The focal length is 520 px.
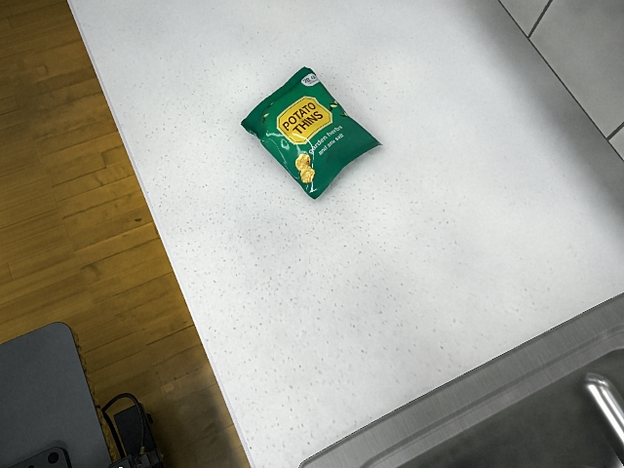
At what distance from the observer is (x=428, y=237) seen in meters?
0.674

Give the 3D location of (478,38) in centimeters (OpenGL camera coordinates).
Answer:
(25.8, 30.4, -80.9)

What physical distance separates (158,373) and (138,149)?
892mm

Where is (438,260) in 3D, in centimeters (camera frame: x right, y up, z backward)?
(16.1, -3.4, -66.3)

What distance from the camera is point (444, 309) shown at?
63.9 centimetres

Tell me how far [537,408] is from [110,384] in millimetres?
1103

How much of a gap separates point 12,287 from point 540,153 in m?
1.419

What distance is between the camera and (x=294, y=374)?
59.8cm

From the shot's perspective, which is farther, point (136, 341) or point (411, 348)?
point (136, 341)

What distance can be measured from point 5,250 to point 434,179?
1.345m

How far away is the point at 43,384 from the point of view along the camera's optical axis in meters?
0.650

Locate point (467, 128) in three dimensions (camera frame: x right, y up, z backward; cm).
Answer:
(22.2, 15.1, -74.4)

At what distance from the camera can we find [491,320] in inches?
25.09

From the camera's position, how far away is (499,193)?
0.706 meters

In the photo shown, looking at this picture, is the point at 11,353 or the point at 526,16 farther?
the point at 526,16

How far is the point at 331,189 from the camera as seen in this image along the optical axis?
0.692 meters

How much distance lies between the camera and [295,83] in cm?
71.5

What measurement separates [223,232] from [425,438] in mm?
341

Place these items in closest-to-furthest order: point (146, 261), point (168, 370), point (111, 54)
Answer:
point (111, 54) < point (168, 370) < point (146, 261)

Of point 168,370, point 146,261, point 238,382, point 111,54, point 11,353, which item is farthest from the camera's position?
point 146,261

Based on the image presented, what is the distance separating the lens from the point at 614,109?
0.715 metres

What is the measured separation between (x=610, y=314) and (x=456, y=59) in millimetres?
420

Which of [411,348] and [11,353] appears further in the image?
[11,353]
